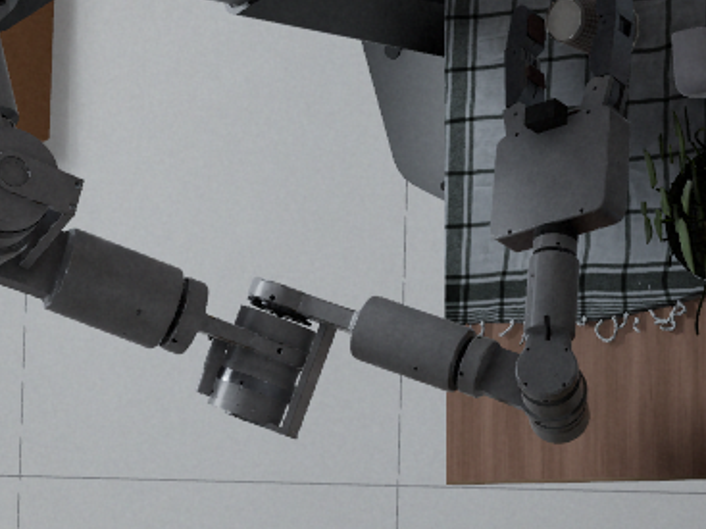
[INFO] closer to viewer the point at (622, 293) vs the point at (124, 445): point at (622, 293)
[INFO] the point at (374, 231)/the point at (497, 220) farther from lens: point at (374, 231)
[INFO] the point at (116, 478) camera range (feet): 17
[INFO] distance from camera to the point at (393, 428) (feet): 15
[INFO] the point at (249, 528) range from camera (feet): 16
